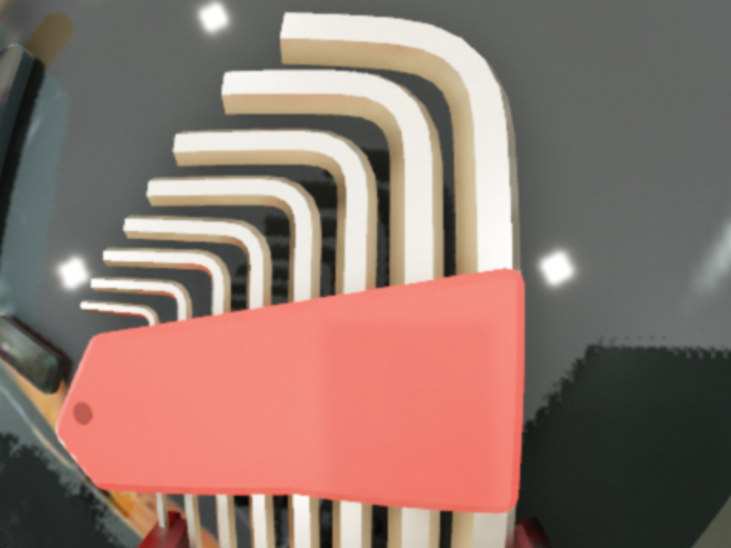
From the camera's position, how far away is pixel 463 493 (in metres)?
0.081

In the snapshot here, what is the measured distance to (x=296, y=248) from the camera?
91 millimetres

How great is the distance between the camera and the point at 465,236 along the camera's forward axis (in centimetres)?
9.1

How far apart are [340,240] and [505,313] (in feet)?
0.104

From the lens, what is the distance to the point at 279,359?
8.4cm

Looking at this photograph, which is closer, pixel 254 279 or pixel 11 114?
pixel 254 279

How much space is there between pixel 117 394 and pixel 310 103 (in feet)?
0.214

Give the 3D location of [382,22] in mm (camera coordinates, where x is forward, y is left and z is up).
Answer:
(93, -3, 50)

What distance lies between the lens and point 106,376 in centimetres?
8.4

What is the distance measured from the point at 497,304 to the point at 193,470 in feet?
0.198

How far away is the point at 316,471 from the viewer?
82 mm

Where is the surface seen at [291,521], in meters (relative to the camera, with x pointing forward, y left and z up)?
(0.087, 0.014, -0.046)

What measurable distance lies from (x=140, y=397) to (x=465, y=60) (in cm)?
8.7

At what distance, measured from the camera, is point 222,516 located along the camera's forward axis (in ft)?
0.286

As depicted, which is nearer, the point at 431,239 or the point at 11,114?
the point at 431,239

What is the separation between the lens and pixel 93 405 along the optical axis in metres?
0.084

